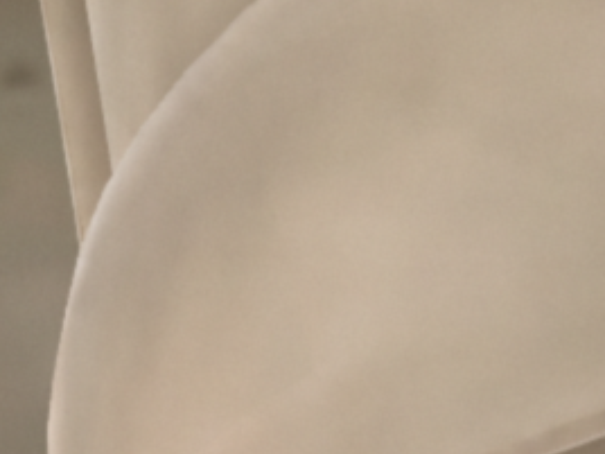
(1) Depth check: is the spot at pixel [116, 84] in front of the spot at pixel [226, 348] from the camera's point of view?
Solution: No
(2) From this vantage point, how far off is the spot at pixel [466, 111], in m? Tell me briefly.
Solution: The distance from the camera to the spot at pixel [466, 111] is 0.034 meters.
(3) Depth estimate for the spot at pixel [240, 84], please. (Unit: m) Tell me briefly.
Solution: The range from the camera to the spot at pixel [240, 84] is 0.041 meters.
